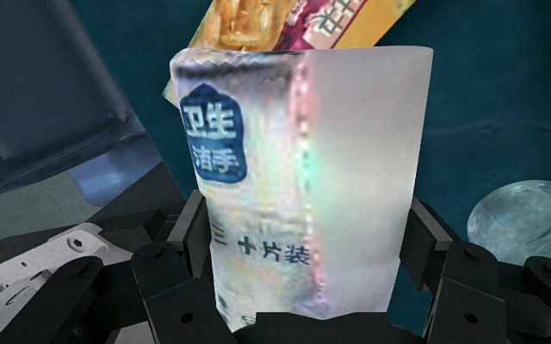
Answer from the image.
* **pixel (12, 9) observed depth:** 27.0 cm
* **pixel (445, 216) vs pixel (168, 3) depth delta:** 3.0 cm
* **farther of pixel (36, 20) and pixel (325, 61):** pixel (36, 20)
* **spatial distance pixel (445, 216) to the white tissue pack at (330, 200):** 14.2 cm
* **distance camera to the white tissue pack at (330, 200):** 9.5 cm
